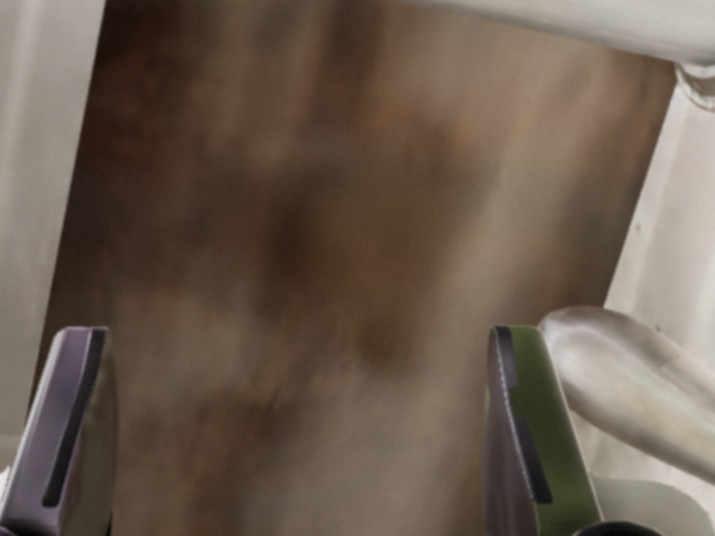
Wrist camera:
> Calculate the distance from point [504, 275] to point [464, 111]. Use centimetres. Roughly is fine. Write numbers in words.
Five centimetres
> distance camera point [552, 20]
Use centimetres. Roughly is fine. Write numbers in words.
Twenty-six centimetres
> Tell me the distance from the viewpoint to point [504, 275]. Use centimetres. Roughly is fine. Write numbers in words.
Thirty-one centimetres
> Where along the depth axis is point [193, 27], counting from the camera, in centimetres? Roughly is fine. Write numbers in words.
Twenty-seven centimetres
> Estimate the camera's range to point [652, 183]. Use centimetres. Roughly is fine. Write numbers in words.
Thirty-one centimetres
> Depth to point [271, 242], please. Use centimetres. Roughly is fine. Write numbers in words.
Twenty-nine centimetres
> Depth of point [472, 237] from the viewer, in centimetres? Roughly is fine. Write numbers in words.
Thirty-one centimetres
